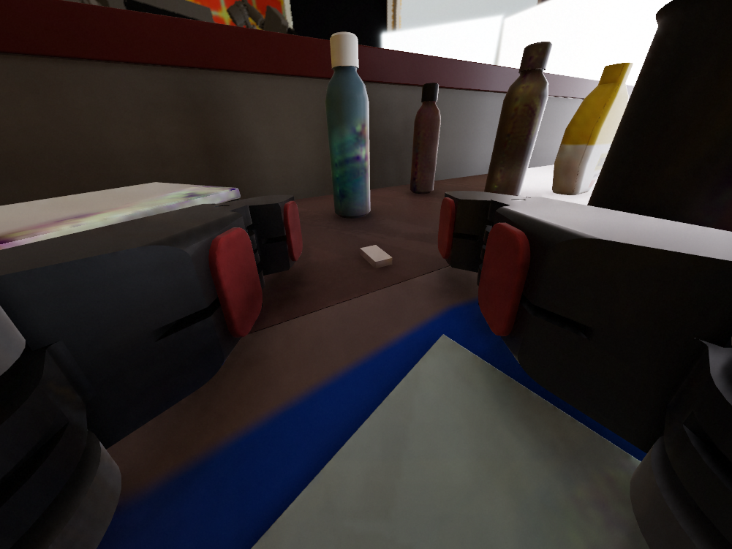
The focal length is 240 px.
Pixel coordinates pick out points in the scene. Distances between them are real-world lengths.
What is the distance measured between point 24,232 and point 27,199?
277 mm

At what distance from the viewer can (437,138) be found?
14.47 inches

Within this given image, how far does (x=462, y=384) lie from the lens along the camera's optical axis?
0.302 feet

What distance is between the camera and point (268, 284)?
16.7 centimetres

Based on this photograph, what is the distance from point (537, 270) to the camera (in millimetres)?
60

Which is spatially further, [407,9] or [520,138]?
[407,9]

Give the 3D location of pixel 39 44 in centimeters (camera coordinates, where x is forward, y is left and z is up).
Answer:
(21.8, 29.6, 21.0)

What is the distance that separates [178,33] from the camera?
254 millimetres

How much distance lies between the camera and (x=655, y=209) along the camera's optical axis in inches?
3.46

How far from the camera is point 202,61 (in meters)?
0.271

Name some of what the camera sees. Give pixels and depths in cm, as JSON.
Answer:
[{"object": "reddish-brown bottle", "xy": [423, 181], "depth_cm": 39.3}, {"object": "small white box", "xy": [379, 255], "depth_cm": 18.9}, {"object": "teal bottle", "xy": [340, 93], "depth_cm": 23.1}, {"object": "dark brown bottle", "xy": [524, 127], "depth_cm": 31.7}]

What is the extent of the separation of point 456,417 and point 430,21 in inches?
21.47

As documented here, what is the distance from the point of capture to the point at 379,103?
392 millimetres

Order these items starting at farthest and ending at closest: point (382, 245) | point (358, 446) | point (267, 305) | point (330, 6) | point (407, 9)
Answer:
point (407, 9) → point (330, 6) → point (382, 245) → point (267, 305) → point (358, 446)

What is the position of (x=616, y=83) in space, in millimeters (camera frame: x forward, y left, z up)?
(309, -326, 248)

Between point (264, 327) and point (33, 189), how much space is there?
13.70 inches

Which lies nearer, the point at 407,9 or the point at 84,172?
the point at 84,172

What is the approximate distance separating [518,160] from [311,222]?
300 millimetres
